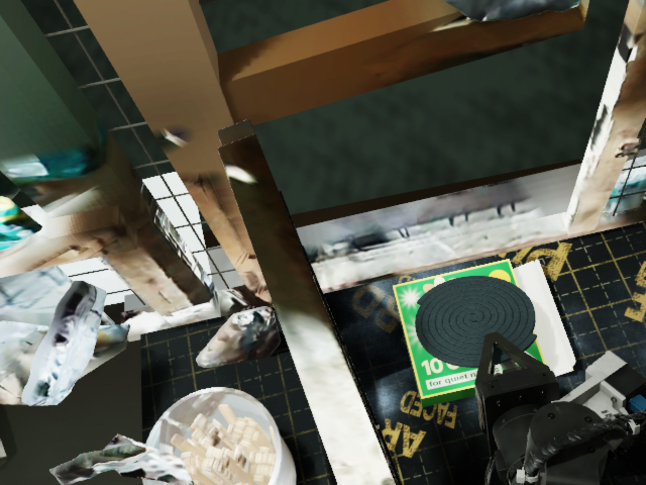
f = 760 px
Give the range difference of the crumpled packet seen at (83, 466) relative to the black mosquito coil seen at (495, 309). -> roughly -0.295 meters
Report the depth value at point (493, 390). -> roughly 0.646 meters
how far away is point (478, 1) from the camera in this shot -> roughly 0.506 meters
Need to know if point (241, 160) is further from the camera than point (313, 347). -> yes
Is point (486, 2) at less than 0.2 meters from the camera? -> no
